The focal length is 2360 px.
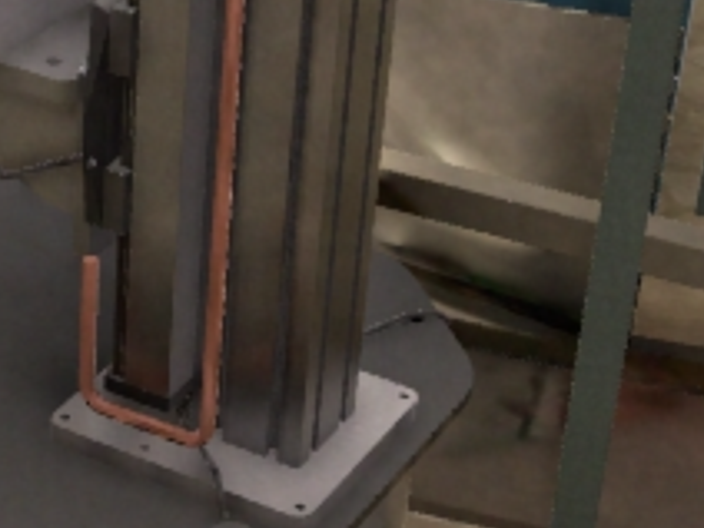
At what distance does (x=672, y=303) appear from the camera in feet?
7.766

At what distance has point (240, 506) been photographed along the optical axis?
57.83 inches

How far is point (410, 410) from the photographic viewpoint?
1.570 metres

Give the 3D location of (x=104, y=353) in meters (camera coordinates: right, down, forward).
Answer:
(-0.170, 0.062, 1.618)

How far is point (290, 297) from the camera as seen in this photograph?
1438mm

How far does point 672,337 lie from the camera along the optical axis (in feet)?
7.590

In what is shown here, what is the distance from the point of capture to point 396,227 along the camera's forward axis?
222.3 cm

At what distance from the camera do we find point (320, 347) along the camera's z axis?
4.806 feet

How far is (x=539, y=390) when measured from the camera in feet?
7.164

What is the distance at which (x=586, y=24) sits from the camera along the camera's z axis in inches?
81.90
